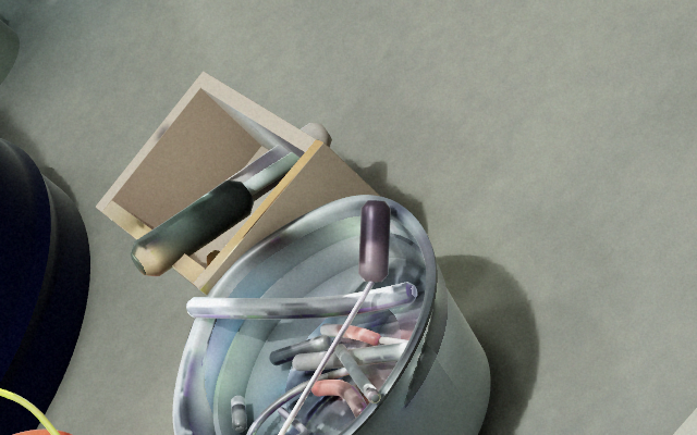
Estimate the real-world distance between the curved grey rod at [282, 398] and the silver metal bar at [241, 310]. 0.10 m.
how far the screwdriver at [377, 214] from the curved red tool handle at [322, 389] 0.17 m.
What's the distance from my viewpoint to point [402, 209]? 2.36 m.
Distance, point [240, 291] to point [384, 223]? 0.20 m.
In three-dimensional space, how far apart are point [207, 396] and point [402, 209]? 0.27 m.
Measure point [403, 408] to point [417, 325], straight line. 0.08 m.
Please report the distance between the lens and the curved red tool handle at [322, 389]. 2.35 m.
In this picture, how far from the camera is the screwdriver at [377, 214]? 2.34 m.
